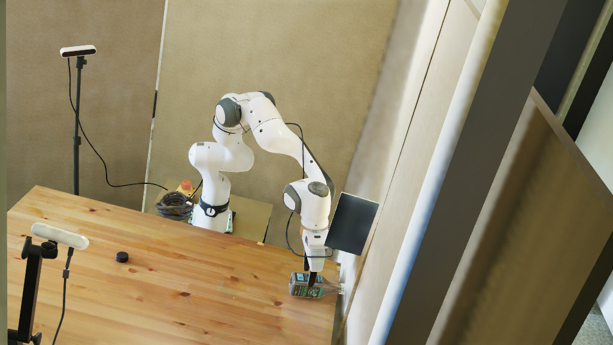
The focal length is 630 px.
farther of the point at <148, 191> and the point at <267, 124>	point at <148, 191>
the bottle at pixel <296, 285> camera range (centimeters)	210
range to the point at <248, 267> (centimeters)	221
